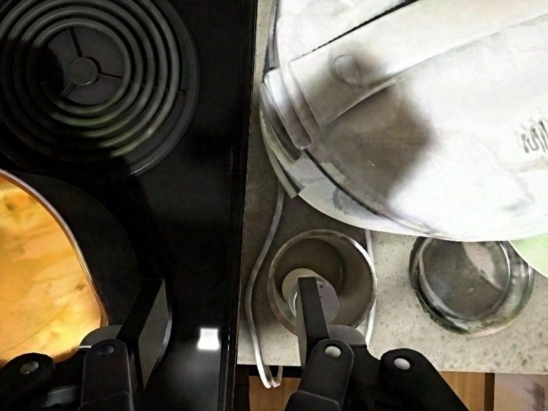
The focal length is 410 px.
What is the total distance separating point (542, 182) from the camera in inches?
9.76

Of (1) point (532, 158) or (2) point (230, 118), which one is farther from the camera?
(2) point (230, 118)

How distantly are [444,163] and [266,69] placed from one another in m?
0.145

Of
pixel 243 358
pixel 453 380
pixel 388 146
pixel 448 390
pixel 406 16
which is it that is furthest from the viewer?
pixel 453 380

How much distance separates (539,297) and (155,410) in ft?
1.488

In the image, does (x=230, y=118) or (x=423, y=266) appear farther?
(x=423, y=266)

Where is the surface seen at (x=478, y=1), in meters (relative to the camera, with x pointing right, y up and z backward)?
(0.104, 0.104, -0.214)

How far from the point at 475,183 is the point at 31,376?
0.775 ft

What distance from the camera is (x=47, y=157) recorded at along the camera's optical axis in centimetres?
42.1

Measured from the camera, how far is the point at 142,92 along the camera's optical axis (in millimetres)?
416

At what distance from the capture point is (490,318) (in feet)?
1.588

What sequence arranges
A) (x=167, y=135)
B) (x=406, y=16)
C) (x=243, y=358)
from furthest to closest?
(x=243, y=358), (x=167, y=135), (x=406, y=16)

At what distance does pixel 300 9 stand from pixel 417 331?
0.387m

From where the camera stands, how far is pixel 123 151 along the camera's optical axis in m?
0.412

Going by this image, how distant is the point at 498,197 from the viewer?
9.73 inches

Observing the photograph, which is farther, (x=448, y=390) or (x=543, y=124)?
(x=543, y=124)

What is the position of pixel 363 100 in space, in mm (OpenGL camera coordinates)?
(52, 61, -242)

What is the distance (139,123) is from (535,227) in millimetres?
347

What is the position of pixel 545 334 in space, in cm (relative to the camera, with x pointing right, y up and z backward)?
(31.9, -15.2, -49.7)

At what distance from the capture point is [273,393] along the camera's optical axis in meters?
1.369

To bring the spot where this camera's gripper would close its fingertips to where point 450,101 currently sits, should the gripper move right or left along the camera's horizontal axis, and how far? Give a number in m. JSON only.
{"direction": "right", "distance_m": 0.122}

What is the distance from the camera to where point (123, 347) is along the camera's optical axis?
0.395ft

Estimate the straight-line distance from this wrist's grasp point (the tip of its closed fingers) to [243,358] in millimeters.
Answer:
329

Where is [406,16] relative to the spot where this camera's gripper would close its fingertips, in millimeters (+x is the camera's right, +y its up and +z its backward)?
(86, 134, -47)

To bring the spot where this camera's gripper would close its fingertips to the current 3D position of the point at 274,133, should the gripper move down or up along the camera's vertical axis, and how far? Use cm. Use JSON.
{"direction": "up", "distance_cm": 8.6}

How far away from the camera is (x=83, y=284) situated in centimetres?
40.3

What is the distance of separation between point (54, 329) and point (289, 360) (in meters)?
0.250
